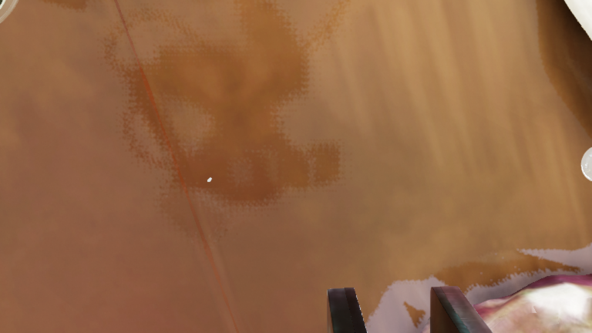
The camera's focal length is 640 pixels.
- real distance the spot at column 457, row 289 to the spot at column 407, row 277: 14.5 centimeters
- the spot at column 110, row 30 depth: 27.1 centimeters
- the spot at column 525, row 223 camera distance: 30.9 centimeters
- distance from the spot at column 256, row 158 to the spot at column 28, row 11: 11.3 centimeters
